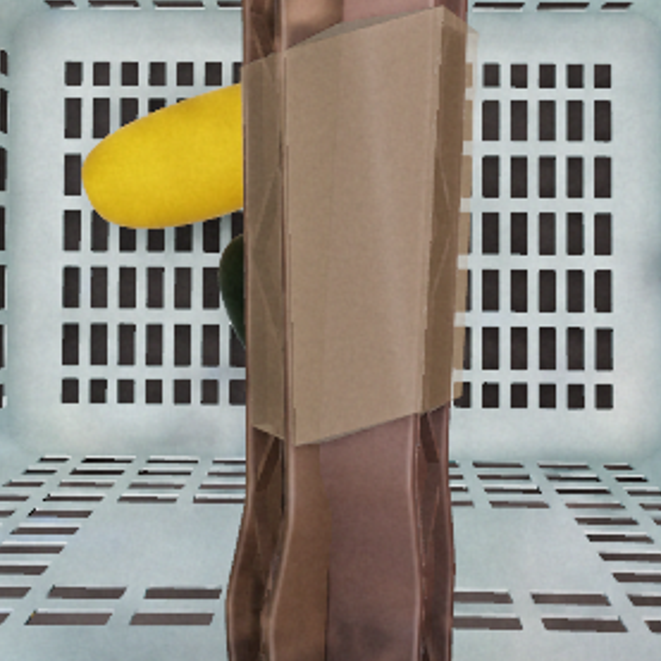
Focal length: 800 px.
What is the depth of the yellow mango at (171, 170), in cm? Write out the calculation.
Real span ≈ 5.2 cm
Opposite edges: (155, 112), (187, 224)
Span in pixels = √((187 - 155)² + (224 - 112)²) = 116 px
Distance = focal length · real span / span in pixels = 800 · 5.2 / 116 = 35.9 cm
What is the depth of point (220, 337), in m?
0.40
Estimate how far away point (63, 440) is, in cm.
39.9
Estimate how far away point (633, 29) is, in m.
0.41
